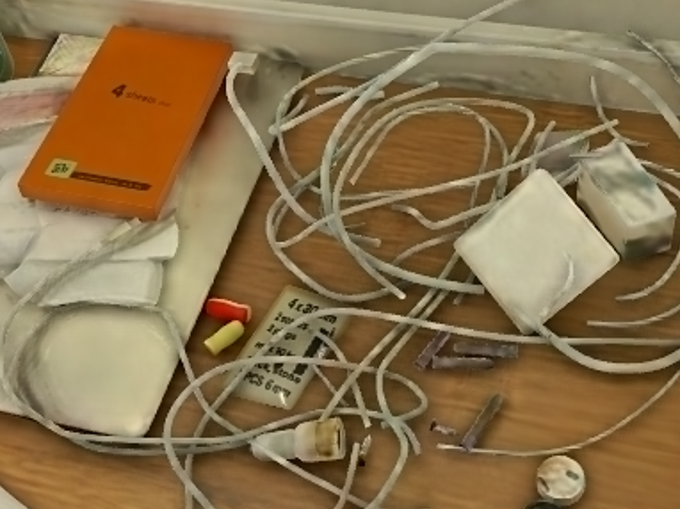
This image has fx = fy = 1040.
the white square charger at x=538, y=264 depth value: 0.603 meters
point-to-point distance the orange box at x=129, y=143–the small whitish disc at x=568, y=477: 0.365 meters
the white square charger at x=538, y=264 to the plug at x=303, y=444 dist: 0.169 meters
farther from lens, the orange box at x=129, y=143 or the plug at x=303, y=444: the orange box
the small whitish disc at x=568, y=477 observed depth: 0.559 meters
